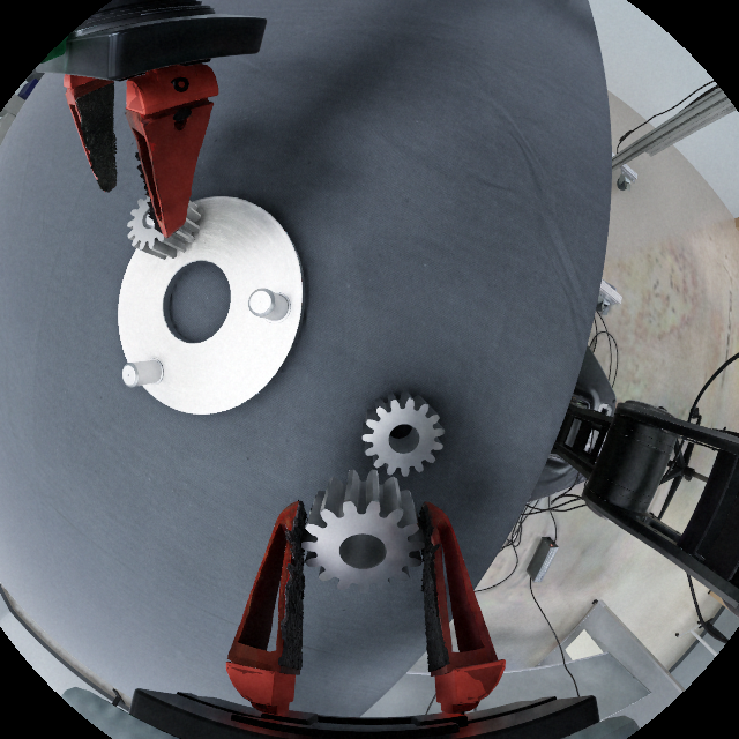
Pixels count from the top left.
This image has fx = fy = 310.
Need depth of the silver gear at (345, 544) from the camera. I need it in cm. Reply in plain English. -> Estimated at 10.1 centimeters.
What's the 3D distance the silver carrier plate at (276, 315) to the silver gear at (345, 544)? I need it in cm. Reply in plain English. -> The distance is about 11.2 centimeters.
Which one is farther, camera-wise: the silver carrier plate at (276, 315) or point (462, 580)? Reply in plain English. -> I think the silver carrier plate at (276, 315).
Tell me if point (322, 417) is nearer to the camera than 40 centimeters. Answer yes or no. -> yes
